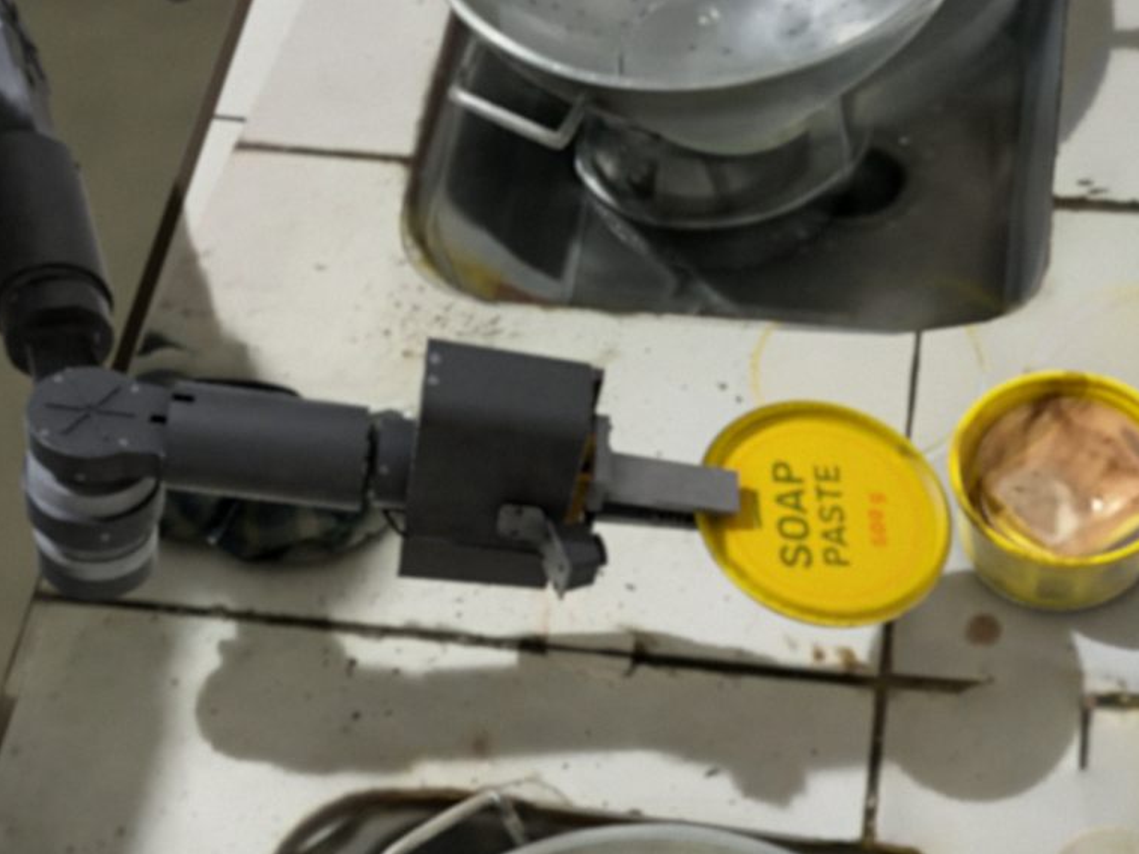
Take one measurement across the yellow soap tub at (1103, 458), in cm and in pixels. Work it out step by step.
True span ≈ 12.5 cm
Edges: (1050, 370), (1095, 603)
Apparent span = √((1095 - 1050)² + (603 - 370)²) = 237 px
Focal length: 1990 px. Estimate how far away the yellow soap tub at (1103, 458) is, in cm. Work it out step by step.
Distance from the camera = focal length × true span / apparent span = 1990 × 12.5 / 237 = 105.0 cm
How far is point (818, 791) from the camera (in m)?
1.001
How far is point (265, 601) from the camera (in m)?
1.066
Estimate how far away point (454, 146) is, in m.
1.236
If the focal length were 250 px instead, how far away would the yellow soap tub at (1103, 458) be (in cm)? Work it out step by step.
Distance from the camera = focal length × true span / apparent span = 250 × 12.5 / 237 = 13.2 cm
